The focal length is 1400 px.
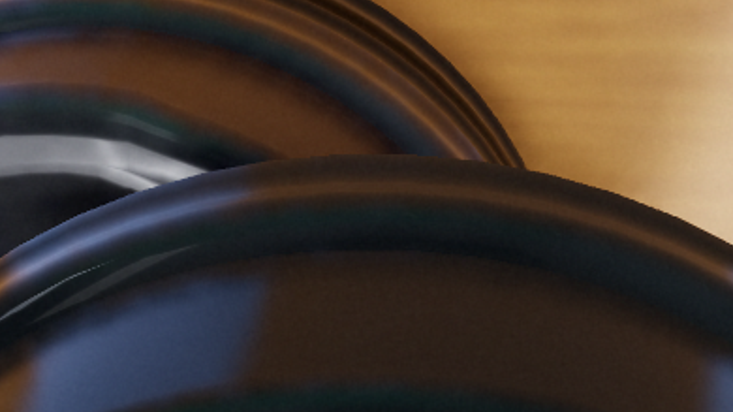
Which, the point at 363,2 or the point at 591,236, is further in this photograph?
the point at 363,2

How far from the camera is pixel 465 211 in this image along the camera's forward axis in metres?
0.076

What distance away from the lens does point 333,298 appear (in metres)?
0.073

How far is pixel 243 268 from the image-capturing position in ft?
0.251

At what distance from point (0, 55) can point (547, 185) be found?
54 mm

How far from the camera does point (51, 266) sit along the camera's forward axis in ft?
0.262

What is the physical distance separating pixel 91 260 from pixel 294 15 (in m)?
0.047

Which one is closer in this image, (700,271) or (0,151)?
(700,271)

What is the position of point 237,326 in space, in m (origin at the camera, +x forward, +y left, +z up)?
(0.073, 0.007, -0.006)

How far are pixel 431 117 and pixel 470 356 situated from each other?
54mm

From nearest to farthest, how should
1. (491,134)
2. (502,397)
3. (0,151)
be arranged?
(502,397) → (0,151) → (491,134)

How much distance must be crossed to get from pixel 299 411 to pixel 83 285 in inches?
0.69

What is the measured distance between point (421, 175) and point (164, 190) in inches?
0.59

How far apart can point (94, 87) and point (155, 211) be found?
0.099ft

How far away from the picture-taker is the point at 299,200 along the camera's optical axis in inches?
3.04

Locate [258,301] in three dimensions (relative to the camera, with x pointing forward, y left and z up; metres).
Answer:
(0.074, 0.006, -0.005)

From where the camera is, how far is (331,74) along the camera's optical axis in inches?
4.60

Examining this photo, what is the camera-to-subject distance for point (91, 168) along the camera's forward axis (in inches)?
4.39

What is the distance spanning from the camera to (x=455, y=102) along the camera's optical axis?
131 mm

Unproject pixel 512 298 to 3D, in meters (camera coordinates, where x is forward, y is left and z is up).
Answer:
(0.074, -0.008, -0.005)

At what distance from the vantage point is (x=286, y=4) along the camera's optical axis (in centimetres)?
12.4

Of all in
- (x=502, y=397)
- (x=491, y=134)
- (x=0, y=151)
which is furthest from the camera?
(x=491, y=134)

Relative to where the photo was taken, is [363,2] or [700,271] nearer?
[700,271]
